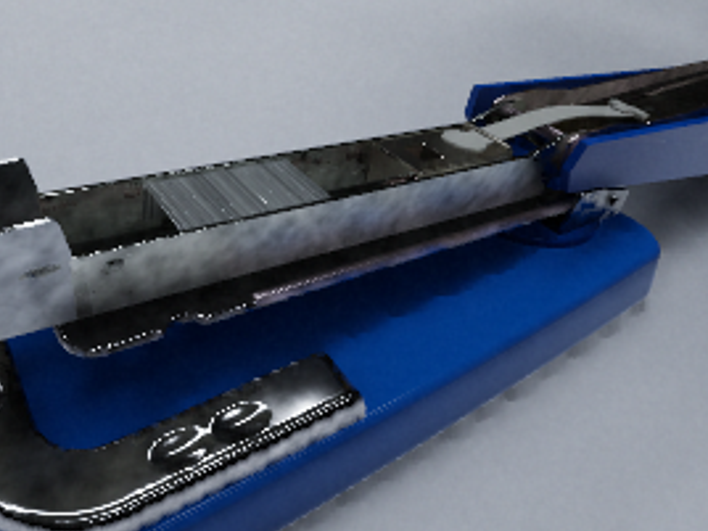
**Question:** Which is the closer of the two, the surface at (x=62, y=276) or the surface at (x=117, y=22)? Tell me briefly.
**Answer:** Should be the surface at (x=62, y=276).

**Question:** the depth at the surface at (x=603, y=323)? Tell me briefly.
**Answer:** 4.9 in or so.

**Question:** Tell me the distance between the camera and the surface at (x=43, y=11). Answer in a sentence.
**Answer:** The depth is 7.9 in.

**Question:** depth from camera for the surface at (x=561, y=96)
Answer in a sentence.
**Answer:** That's 5.3 in.

**Question:** Can you tell if the surface at (x=225, y=281) is more than 1 in away from the camera?
**Answer:** Yes.

**Question:** Looking at this photo, what's the depth of the surface at (x=450, y=482)? Answer in a sentence.
**Answer:** I'd estimate 3.6 in.

**Question:** Roughly how far is the surface at (x=561, y=96) from the surface at (x=225, y=281) in the actual scene? Answer in a sentence.
**Answer:** It comes to 3.6 in.

